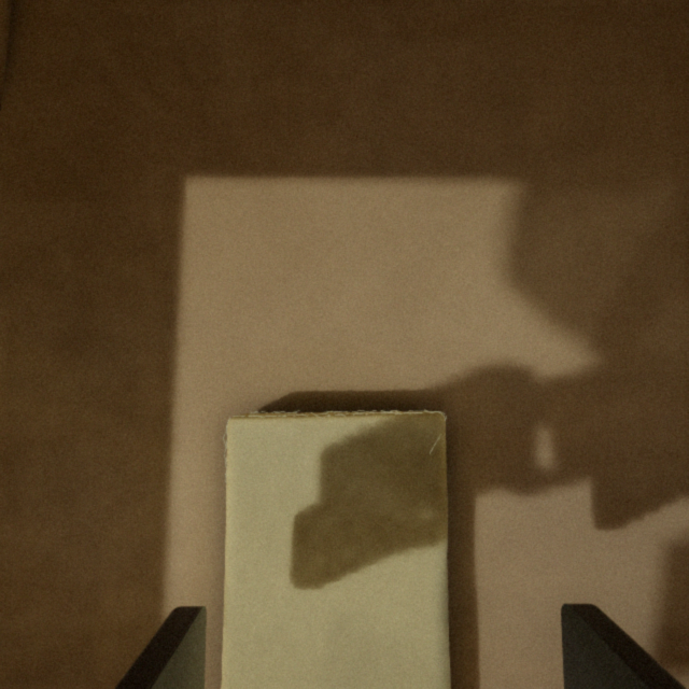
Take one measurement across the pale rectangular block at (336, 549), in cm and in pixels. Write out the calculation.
Actual size ~ 6.5 cm
Endpoints: (225, 549), (446, 549)
Size in pixels = 446 - 225 = 221 px
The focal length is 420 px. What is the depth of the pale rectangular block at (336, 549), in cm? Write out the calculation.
Distance from the camera = focal length * actual size / size in pixels = 420 * 6.5 / 221 = 12.4 cm
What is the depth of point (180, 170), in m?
0.16
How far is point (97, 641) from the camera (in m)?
0.14
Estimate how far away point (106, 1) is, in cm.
16.9
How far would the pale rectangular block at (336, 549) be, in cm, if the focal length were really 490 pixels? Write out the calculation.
Distance from the camera = focal length * actual size / size in pixels = 490 * 6.5 / 221 = 14.4 cm
